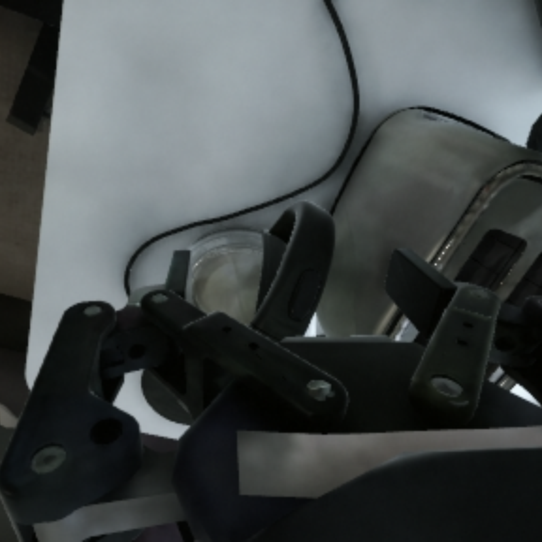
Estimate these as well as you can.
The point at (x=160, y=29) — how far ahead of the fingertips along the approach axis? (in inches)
The point at (x=160, y=29): 10.5 inches.
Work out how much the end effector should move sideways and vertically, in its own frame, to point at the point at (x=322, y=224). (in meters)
Shift 0.058 meters right and 0.031 meters down.
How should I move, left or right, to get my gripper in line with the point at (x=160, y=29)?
Left, no doubt.
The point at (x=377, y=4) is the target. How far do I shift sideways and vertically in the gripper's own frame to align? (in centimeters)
It's 12.6 centimeters right and 14.1 centimeters up.
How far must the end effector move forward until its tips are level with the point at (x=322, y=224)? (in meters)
0.133 meters more.
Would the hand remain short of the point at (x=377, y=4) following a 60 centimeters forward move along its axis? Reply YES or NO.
NO
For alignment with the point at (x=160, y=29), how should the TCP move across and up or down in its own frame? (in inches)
Move the gripper 3.1 inches left and 4.8 inches up.
